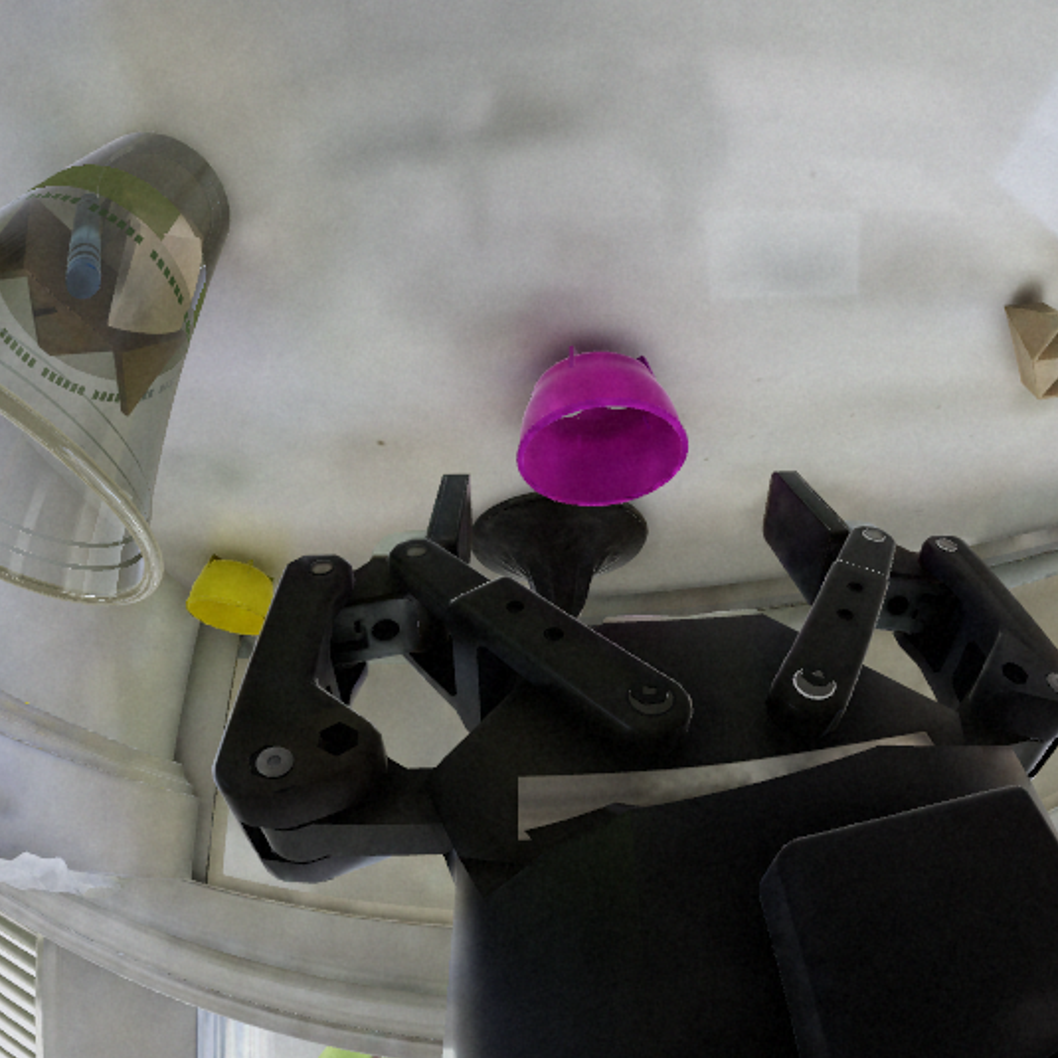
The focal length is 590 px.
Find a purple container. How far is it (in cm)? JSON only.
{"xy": [576, 457], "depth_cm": 23.2}
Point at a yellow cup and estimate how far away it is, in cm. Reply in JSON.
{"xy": [248, 588], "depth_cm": 32.6}
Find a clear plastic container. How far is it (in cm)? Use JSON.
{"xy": [20, 404], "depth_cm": 6.5}
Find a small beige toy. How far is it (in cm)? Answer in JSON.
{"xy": [1029, 331], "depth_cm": 16.7}
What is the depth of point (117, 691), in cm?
29.5
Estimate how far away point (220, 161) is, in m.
0.145
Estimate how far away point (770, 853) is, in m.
0.034
